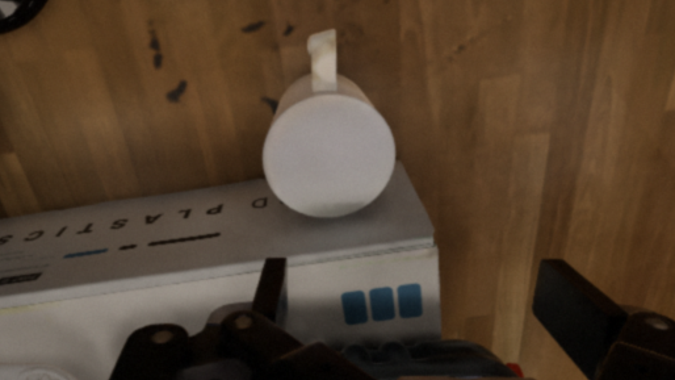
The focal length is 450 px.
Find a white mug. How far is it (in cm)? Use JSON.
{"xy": [344, 145], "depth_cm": 24.2}
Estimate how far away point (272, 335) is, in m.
0.105
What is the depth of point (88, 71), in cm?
30.1
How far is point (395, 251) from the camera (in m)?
0.238
